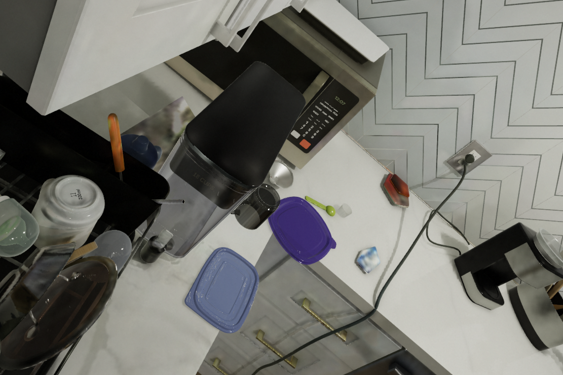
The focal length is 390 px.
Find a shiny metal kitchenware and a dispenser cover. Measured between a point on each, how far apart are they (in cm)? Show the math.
Shiny metal kitchenware: pixel (7, 310), depth: about 40.7 cm
Dispenser cover: pixel (267, 117), depth: about 72.2 cm
Difference across the image: about 35.0 cm
Depth difference = 72.2 - 40.7 = 31.5 cm
Total distance = sqrt(difference across the image^2 + depth difference^2) = sqrt(35.0^2 + 31.5^2) = 47.1 cm
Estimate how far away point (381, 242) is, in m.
1.15
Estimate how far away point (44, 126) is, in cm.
59.4
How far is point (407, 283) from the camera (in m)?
1.10
